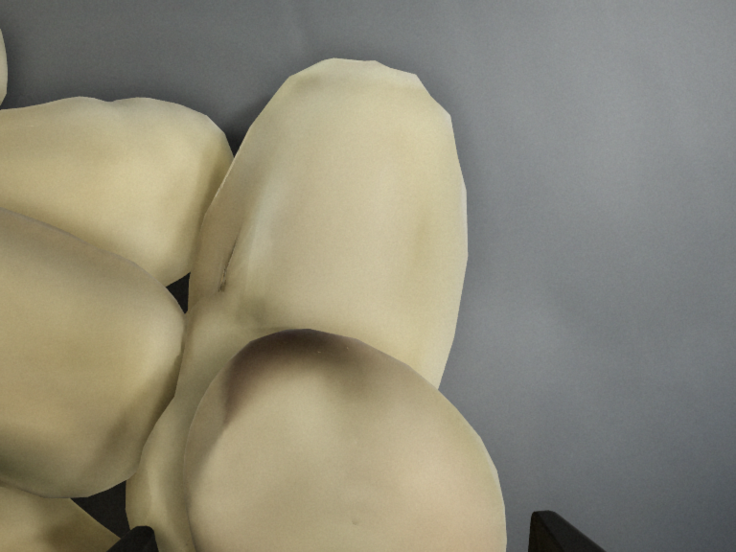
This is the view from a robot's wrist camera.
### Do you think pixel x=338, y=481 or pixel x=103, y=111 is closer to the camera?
pixel x=338, y=481

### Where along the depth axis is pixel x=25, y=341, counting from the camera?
approximately 9.9 centimetres

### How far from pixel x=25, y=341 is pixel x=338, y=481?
approximately 4.3 centimetres

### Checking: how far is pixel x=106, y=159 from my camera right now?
approximately 12.1 centimetres

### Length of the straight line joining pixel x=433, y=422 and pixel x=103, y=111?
approximately 7.1 centimetres

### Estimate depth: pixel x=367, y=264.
approximately 9.7 centimetres

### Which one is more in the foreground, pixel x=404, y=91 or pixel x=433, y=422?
pixel x=433, y=422

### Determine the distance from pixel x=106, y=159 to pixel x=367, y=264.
approximately 4.6 centimetres

